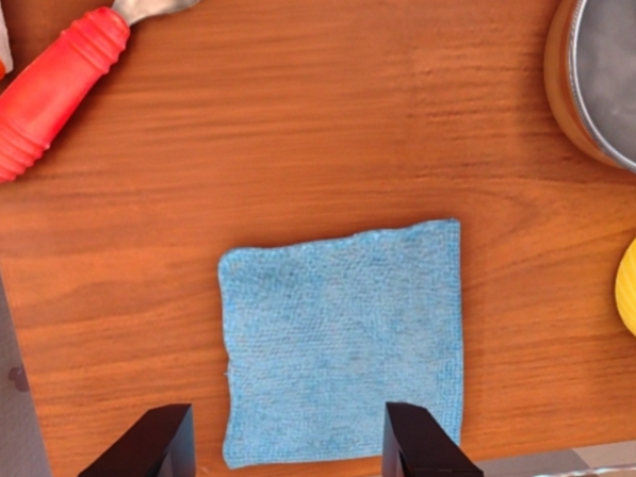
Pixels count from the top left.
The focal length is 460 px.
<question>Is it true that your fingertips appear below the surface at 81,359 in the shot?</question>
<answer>Yes.</answer>
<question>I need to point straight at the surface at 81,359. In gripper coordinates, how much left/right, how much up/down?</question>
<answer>93 mm left, 12 mm down.</answer>
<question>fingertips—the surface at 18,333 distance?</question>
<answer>Roughly 137 mm.</answer>
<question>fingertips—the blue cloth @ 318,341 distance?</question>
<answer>Roughly 67 mm.</answer>
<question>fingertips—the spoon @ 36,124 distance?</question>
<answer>Roughly 139 mm.</answer>
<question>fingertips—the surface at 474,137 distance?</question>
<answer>Roughly 136 mm.</answer>
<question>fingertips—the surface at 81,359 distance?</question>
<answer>Roughly 117 mm.</answer>
